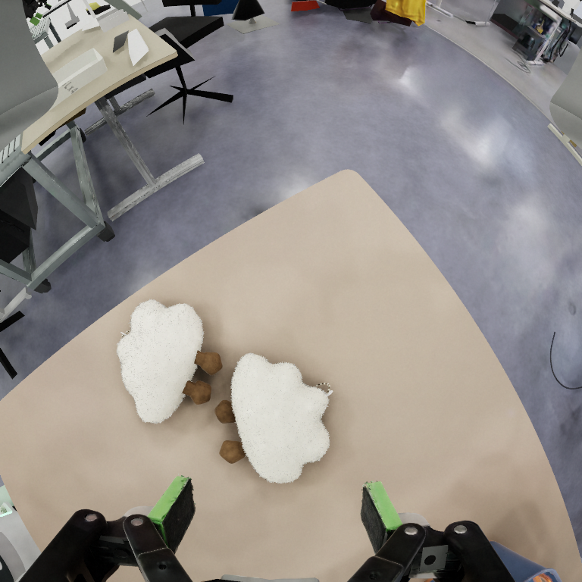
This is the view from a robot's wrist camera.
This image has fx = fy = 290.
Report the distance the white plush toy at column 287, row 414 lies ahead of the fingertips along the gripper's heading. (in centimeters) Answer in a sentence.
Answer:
Projected onto the approach axis, the distance from the fingertips to the white plush toy at column 287, row 414 comes to 6.1 centimeters.
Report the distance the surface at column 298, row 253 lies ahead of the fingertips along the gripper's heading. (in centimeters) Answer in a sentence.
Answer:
Projected onto the approach axis, the distance from the fingertips to the surface at column 298, row 253 comes to 12.9 centimeters.
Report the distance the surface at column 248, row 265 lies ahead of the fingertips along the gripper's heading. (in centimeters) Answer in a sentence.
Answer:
Projected onto the approach axis, the distance from the fingertips to the surface at column 248, row 265 comes to 12.8 centimeters.
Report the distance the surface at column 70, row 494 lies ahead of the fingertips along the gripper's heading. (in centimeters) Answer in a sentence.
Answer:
Projected onto the approach axis, the distance from the fingertips to the surface at column 70, row 494 comes to 7.6 centimeters.
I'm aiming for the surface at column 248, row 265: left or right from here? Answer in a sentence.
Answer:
Relative to the end effector, the surface at column 248, row 265 falls on the left.
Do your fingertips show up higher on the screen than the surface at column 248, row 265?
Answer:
No.
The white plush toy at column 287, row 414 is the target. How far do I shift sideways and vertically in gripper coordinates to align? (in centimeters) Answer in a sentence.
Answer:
Aligning the claw with the white plush toy at column 287, row 414 in the gripper's own frame takes 0.5 centimeters right and 2.1 centimeters up.
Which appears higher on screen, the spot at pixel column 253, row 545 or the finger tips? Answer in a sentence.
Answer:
The finger tips are higher in the image.
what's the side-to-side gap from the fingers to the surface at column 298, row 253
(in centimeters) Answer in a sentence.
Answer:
The lateral offset of the surface at column 298, row 253 from the gripper fingertips is 1.5 centimeters right.
